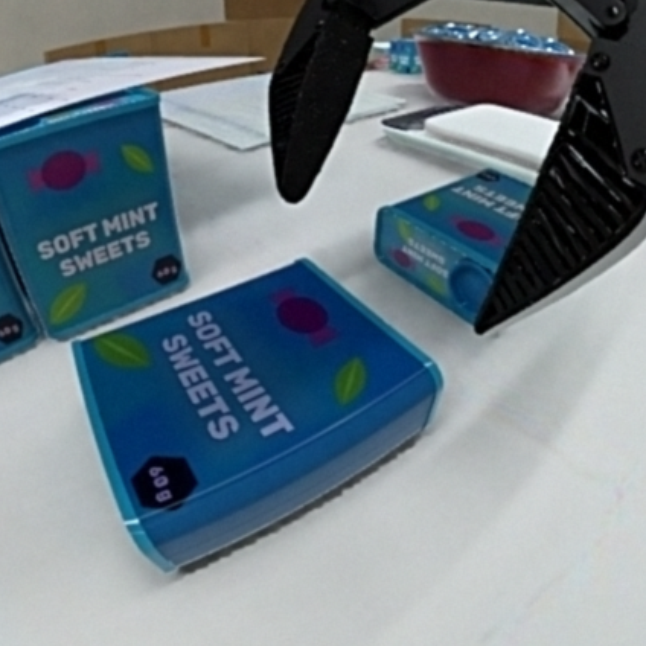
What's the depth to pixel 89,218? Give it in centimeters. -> 15.8
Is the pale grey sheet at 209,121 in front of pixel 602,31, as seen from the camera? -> No
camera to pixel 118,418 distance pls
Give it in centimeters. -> 11.1
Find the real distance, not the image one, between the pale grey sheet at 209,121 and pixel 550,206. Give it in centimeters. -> 46.2
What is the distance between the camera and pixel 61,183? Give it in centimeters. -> 14.1
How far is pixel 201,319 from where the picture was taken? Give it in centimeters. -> 14.5
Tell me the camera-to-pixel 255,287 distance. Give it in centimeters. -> 15.9
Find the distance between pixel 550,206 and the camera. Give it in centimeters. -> 8.1
